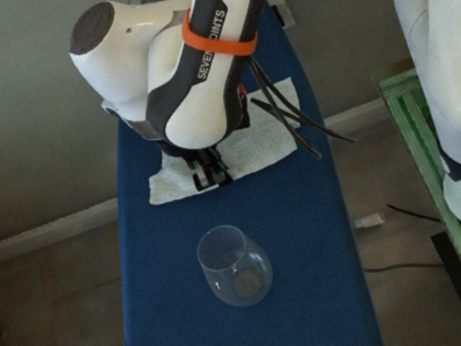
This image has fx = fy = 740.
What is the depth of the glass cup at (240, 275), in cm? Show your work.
True size ≈ 11.5 cm
Edges: (216, 226), (255, 304)
Size in pixels = √((255 - 216)² + (304 - 226)²) = 87 px
Distance from the camera = focal length · true size / size in pixels = 740 · 11.5 / 87 = 97.8 cm
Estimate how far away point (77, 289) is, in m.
2.27
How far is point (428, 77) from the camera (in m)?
0.72
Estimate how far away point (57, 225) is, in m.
2.34
